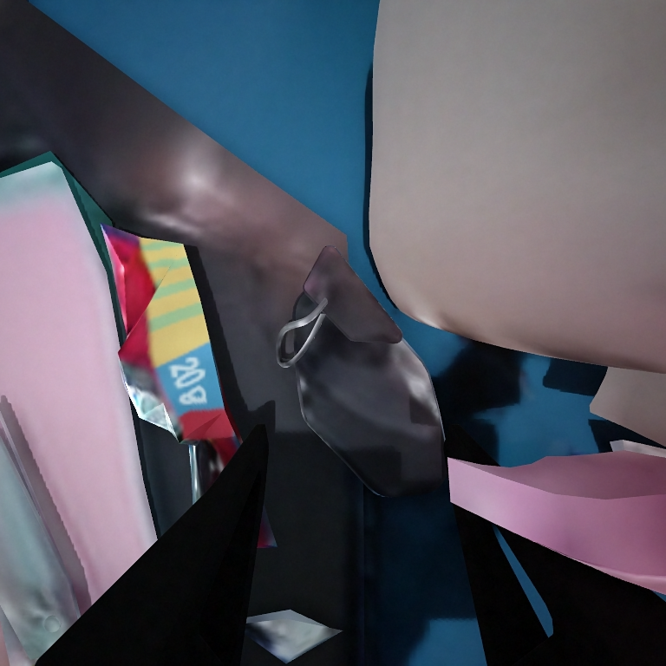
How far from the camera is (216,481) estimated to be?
9.3 centimetres

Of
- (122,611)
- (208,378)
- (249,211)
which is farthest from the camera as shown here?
(249,211)

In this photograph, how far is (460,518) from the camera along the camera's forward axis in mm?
114

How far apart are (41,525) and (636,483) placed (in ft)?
0.61

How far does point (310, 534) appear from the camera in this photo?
143 millimetres

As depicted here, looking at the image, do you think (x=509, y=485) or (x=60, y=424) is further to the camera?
(x=60, y=424)

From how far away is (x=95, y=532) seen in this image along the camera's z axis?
141 millimetres

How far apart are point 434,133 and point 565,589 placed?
90 millimetres

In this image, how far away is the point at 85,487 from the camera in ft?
0.47

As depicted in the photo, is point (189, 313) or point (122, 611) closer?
point (122, 611)

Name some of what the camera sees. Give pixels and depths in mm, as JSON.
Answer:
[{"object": "white scrap", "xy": [293, 631], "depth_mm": 134}, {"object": "candy wrapper", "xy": [186, 370], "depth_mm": 128}]

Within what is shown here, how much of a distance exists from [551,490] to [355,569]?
100 mm

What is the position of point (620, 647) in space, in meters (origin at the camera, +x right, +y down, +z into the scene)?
(0.046, 0.050, 0.056)

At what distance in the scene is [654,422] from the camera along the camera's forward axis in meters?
0.10

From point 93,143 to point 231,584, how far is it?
0.18 meters

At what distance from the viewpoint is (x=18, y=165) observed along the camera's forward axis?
0.492 ft

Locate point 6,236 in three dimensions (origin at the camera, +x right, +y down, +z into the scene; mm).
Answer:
(-134, -40, 145)

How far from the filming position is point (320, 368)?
128mm
